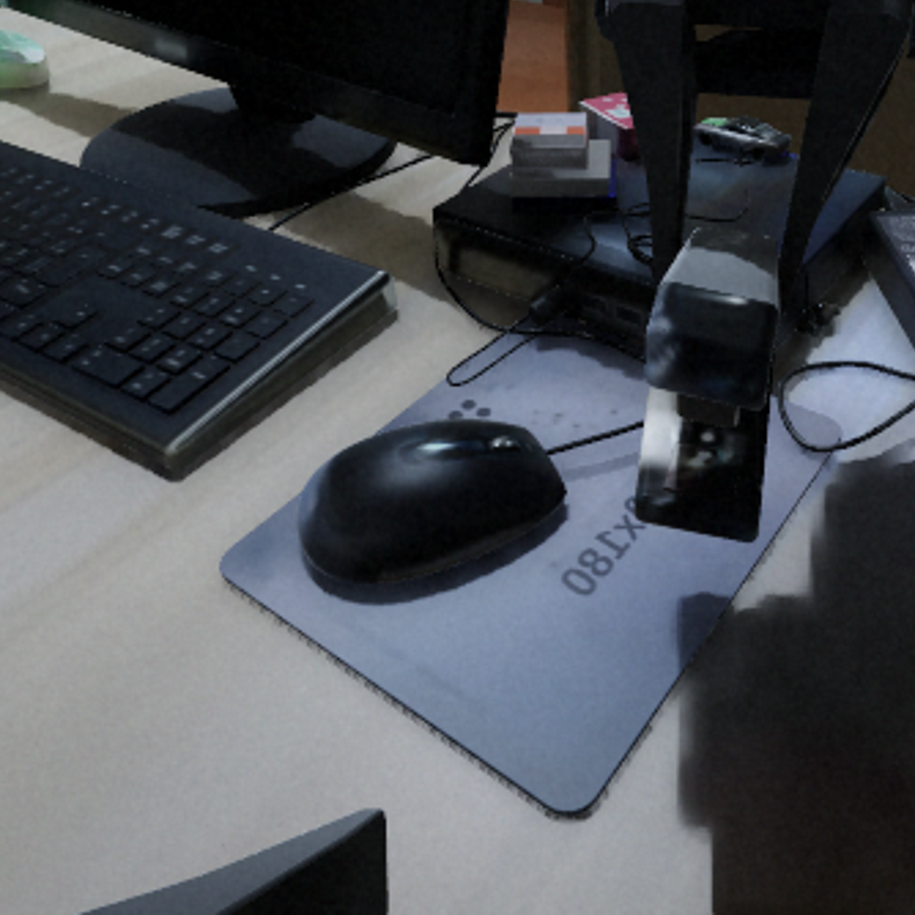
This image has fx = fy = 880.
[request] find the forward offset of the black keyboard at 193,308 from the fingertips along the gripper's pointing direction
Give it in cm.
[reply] 35.9 cm
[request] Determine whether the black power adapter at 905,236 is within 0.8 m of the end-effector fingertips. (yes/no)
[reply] yes
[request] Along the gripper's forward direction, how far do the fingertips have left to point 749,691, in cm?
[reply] 18.9 cm
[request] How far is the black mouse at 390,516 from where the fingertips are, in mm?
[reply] 234 mm
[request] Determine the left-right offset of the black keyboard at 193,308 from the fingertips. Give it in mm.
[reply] left by 210 mm
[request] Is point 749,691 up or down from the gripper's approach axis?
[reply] down
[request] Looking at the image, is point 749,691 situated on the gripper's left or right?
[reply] right
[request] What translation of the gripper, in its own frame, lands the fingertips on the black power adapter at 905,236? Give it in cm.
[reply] right by 15.9 cm; up by 10.6 cm; forward by 38.0 cm
